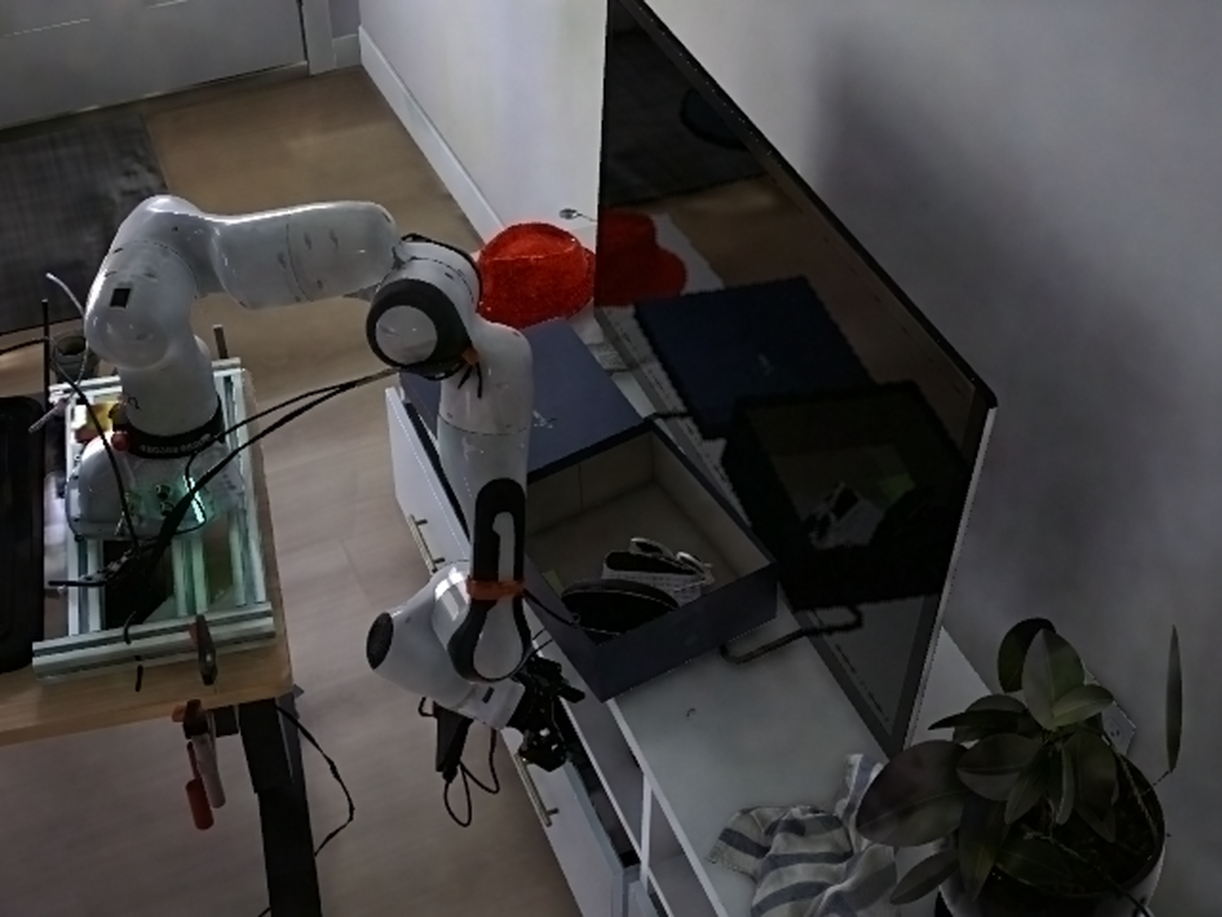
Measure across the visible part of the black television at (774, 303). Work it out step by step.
Real size: about 87.1 cm
Edge pixels: (675, 34), (922, 700)
Size in pixels = sqrt((922 - 675)^2 + (700 - 34)^2) = 710 px
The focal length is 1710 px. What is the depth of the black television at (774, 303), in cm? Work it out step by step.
Depth = focal length * real size / size in pixels = 1710 * 87.1 / 710 = 209.8 cm
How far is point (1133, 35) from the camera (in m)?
1.684
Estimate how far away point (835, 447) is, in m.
1.999
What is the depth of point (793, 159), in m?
2.421
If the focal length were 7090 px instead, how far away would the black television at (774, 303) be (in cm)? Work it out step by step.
Depth = focal length * real size / size in pixels = 7090 * 87.1 / 710 = 869.8 cm
